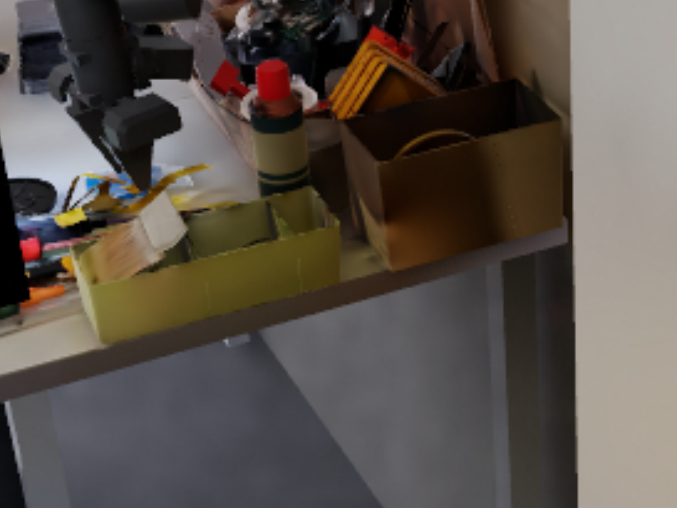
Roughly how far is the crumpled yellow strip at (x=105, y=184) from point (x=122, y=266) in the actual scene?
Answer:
0.19 meters
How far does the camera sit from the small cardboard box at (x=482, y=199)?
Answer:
1.69 meters
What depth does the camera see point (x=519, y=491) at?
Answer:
1.92 meters
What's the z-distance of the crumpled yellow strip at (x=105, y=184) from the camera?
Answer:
1.78 meters
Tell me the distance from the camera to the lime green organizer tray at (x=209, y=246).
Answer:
1.70 meters
